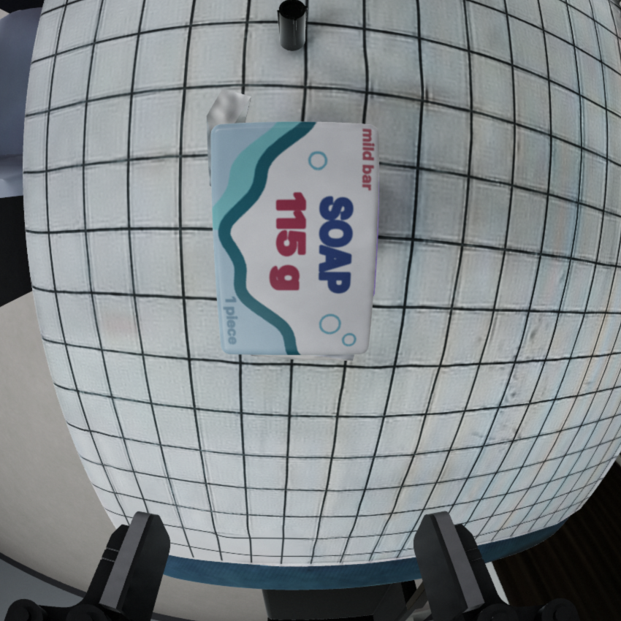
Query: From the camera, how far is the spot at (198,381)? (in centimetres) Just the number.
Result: 23.6
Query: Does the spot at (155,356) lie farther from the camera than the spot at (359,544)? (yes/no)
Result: No
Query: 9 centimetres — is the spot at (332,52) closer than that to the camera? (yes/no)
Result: No
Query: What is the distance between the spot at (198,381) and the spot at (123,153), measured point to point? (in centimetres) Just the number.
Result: 17.0
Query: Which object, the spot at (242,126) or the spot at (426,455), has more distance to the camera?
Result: spot at (426,455)
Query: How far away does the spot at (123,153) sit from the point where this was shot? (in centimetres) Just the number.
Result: 17.6
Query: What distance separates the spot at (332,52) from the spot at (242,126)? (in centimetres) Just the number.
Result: 12.9
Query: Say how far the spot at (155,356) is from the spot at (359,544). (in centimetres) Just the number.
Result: 31.4
